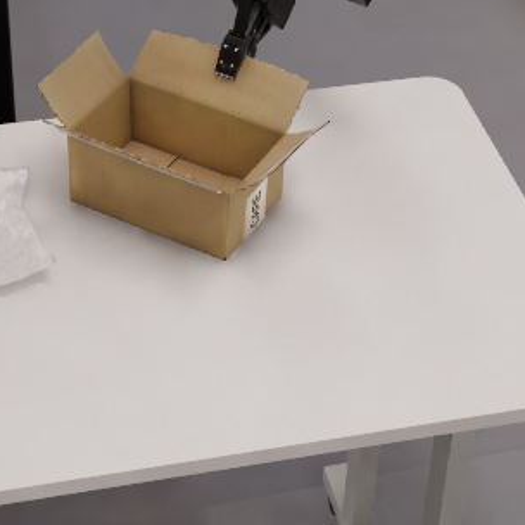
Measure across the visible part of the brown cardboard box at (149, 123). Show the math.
Physical span ~ 30.5 cm
Edge pixels: (40, 81), (282, 176)
Span in pixels = sqrt((282 - 40)**2 + (176 - 81)**2) = 260 px
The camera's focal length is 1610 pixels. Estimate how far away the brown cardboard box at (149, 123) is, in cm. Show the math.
Distance = focal length * physical span / span in pixels = 1610 * 30.5 / 260 = 188.9 cm
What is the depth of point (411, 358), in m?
1.737
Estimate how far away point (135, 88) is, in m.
1.973
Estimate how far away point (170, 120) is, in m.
1.971
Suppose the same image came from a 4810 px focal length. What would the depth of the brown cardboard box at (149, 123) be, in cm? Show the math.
Distance = focal length * physical span / span in pixels = 4810 * 30.5 / 260 = 564.2 cm
